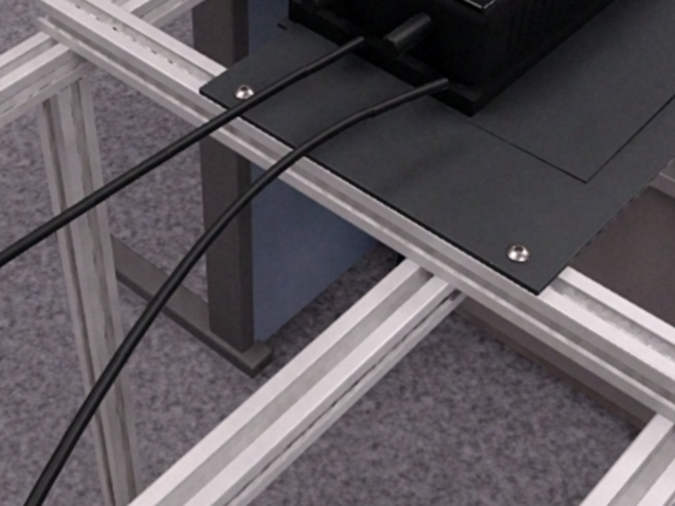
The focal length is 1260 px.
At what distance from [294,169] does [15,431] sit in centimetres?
69.6

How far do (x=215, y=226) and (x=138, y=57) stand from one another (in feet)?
0.492

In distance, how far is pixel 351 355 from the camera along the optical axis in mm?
442

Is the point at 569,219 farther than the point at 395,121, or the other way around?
the point at 395,121

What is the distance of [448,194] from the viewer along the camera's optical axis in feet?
1.526

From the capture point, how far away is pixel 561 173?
0.475m

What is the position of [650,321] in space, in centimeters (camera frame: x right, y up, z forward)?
(10.5, -2.3, 43.1)

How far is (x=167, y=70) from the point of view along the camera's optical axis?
1.685 ft

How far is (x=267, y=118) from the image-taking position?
49.1 cm

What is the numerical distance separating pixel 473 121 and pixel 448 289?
7.0 cm

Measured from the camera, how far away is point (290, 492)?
1080 millimetres

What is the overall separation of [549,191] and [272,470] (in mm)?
144

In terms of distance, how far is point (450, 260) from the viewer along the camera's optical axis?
46.5 centimetres

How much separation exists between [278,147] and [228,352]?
68.9 cm

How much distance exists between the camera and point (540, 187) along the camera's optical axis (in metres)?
0.469

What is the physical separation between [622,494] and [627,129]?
14.7 cm

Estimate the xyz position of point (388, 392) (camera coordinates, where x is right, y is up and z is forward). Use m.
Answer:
(0.046, -0.126, 1.156)

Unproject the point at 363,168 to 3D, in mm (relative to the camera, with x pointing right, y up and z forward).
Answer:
(10, 32, 473)

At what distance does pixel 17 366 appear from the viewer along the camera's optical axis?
1159 mm
